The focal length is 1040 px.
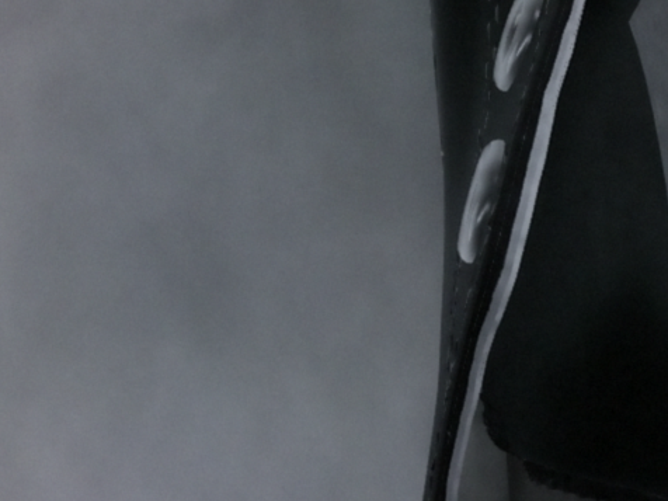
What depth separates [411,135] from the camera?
0.616 ft

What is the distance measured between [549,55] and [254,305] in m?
0.13

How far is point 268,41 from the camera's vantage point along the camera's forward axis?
8.01 inches

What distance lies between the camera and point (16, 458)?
8.69 inches

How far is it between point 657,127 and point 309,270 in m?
0.12

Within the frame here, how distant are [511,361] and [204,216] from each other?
0.356 feet

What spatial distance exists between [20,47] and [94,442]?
0.09 metres

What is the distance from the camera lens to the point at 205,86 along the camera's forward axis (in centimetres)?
20.9

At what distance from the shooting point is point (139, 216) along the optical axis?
213 mm

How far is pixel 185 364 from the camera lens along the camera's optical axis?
20.4cm

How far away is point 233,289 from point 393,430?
0.138ft

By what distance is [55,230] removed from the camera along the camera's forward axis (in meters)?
0.22

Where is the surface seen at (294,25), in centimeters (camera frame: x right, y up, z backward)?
(-0.8, 4.3, -20.1)

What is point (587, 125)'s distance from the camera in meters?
0.09

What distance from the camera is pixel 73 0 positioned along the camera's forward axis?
0.744 feet

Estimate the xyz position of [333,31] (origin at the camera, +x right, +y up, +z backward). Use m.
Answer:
(0.000, 0.041, -0.197)

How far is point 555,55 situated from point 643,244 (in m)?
0.02

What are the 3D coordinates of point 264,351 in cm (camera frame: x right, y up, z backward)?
(-1.3, -1.9, -19.7)
